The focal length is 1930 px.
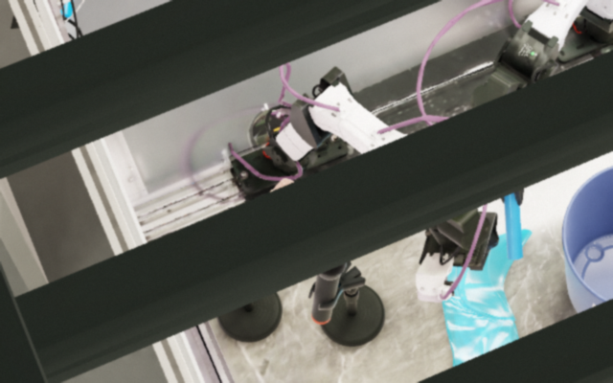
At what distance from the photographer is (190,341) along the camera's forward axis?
335.0 cm

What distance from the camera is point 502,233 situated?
3367mm

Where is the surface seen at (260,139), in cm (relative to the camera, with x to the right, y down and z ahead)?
(-8.3, -9.3, 345.5)

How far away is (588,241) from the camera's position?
3345 mm

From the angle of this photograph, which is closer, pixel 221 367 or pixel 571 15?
pixel 571 15

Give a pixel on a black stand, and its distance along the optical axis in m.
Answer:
[348,327], 3.295 m

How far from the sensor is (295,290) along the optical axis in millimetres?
3341

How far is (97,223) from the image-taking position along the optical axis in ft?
13.801

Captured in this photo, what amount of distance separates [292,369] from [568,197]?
1.874ft

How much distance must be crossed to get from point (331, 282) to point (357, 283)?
0.324 ft

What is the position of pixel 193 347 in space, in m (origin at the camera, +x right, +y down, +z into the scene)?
(-0.195, 0.269, 3.346)

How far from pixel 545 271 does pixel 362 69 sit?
0.495m

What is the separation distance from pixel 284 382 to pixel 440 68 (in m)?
0.641

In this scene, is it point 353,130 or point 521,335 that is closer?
point 353,130

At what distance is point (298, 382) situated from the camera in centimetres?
328.3

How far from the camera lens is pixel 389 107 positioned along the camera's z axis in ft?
11.332

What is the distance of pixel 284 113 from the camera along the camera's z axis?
3.471 metres

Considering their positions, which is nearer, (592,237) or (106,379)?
(592,237)
